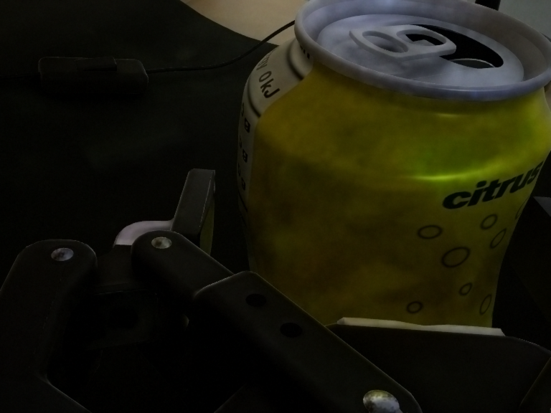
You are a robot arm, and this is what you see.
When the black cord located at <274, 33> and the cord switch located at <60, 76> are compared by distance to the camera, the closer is the cord switch.
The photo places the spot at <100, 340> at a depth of 11 cm.
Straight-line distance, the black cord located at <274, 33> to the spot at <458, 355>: 32 cm.
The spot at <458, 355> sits 10 cm from the camera.
